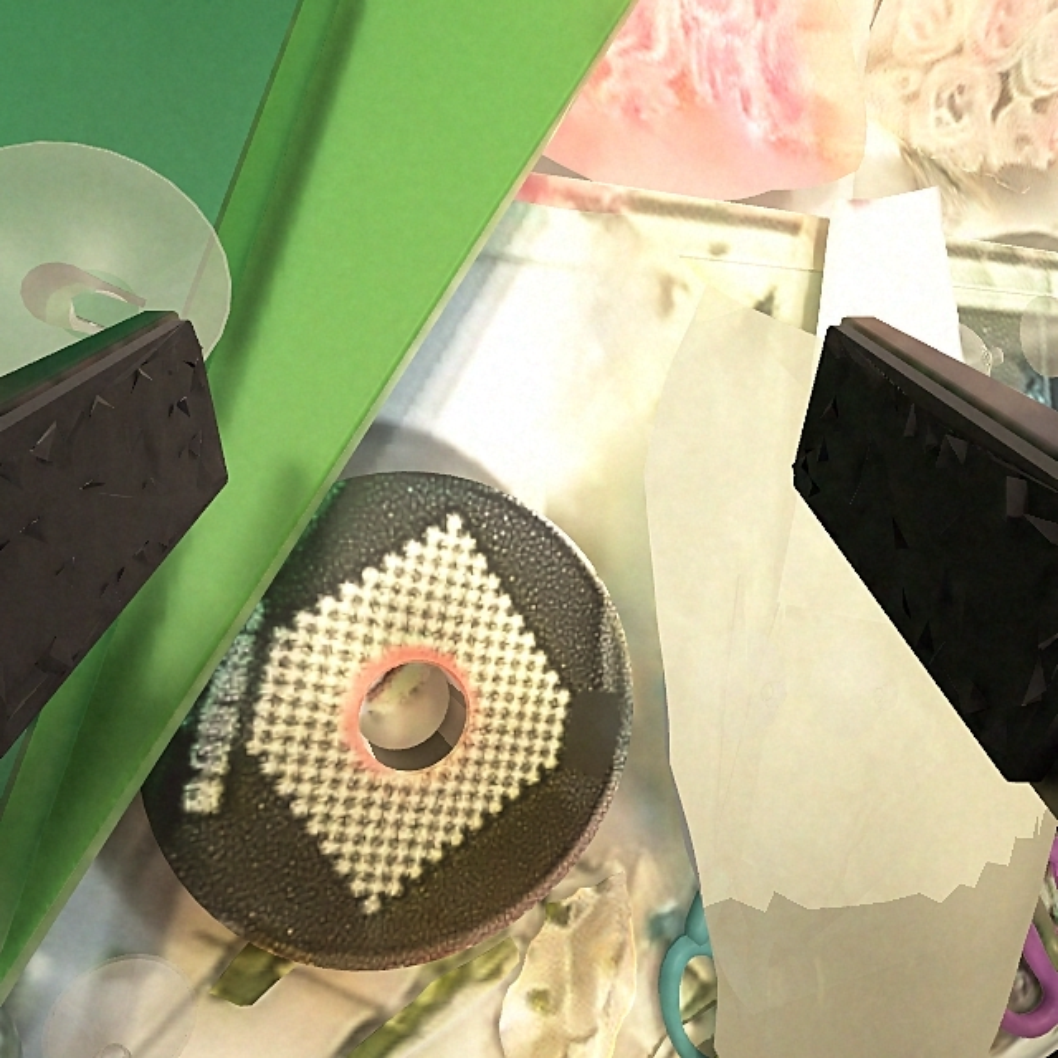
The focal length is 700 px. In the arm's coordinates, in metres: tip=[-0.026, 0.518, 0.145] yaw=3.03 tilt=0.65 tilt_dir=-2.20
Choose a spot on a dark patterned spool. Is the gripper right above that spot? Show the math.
Dark patterned spool: pixel (425, 822)
Going straight down, the gripper lands at: (371, 481)
Offset right in the image ≈ 0.018 m
Offset up in the image ≈ -0.106 m
Image right, in the arm's axes = (cos(yaw), sin(yaw)) = (cos(3.03), sin(3.03)) = (-0.994, 0.111)
Image up, in the arm's axes = (-sin(yaw), cos(yaw)) = (-0.111, -0.994)
Move = offset right × image right + offset up × image up = 0.018 × (-0.994, 0.111) + (-0.106) × (-0.111, -0.994) = (-0.006, 0.107) m
Target = tip + move = (-0.026, 0.518) + (-0.006, 0.107) = (-0.032, 0.625) m
Distance to move = √((-0.006)² + 0.107²) = 0.107 m
Lined up (within 0.02 m)? 0.107 ≥ 0.02, so no
